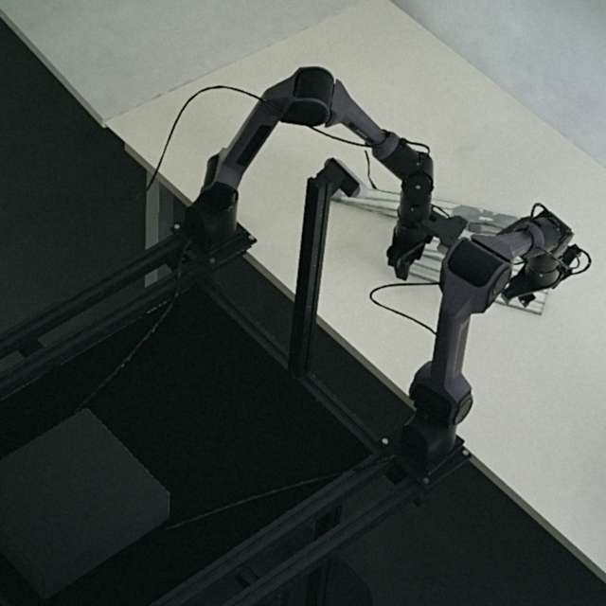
**Determine the distance from the point at (x=265, y=312) to the point at (x=228, y=31). (in meters)**
0.78m

**distance from camera to the point at (x=168, y=378)? (in meters)**
3.60m

**How far away from the viewer does the point at (x=299, y=370) sit? (in meters)**
3.61m

**Give me the range from the camera to the point at (x=265, y=312). (in meters)**
4.69m

**please estimate depth for the point at (x=228, y=31)
(in meters)**
4.18m

**Find the depth of the point at (x=431, y=540). (in meters)**
4.32m

